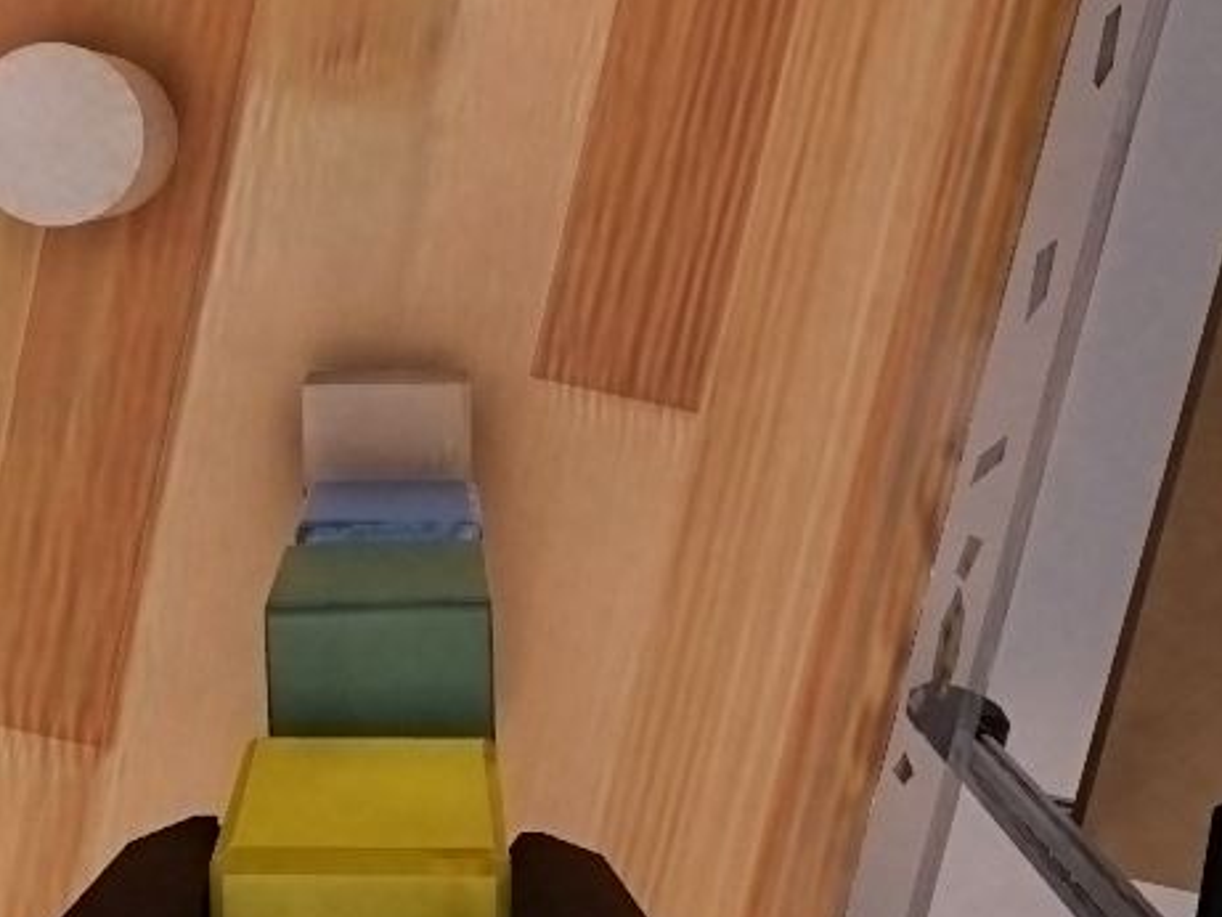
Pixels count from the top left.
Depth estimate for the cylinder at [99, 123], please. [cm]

22 cm

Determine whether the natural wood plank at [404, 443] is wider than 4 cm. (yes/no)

no

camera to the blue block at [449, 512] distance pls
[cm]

22 cm

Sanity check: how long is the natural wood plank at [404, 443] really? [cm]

3 cm

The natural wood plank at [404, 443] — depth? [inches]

9 in

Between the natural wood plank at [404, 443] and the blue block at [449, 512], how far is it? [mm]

25 mm

